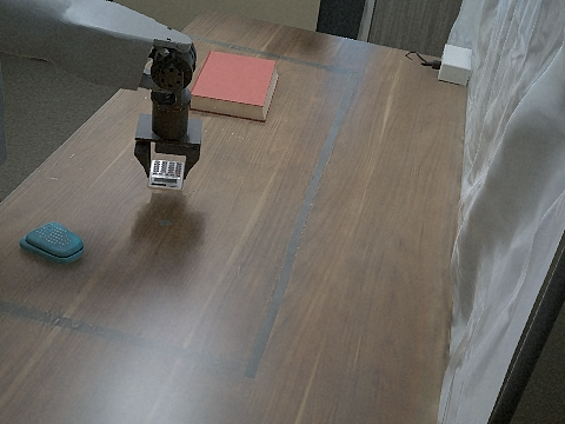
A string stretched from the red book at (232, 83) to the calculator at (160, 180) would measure 17.6 inches.
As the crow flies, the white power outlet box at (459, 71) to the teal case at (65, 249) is 44.0 inches.
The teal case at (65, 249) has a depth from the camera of 43.7 inches.
